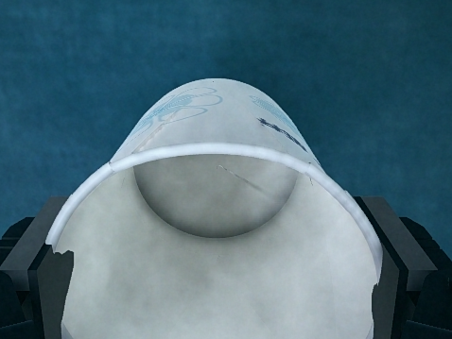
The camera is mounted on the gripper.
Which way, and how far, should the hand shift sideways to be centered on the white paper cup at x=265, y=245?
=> 1.5 centimetres to the right
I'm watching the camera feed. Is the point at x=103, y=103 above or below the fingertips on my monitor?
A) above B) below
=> A
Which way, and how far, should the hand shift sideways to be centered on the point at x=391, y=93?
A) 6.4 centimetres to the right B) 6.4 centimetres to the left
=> A
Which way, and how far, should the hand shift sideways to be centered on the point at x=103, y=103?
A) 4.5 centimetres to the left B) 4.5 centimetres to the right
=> A
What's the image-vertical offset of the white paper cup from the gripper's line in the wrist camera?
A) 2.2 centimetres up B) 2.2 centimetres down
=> B
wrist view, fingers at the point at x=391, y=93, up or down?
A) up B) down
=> A
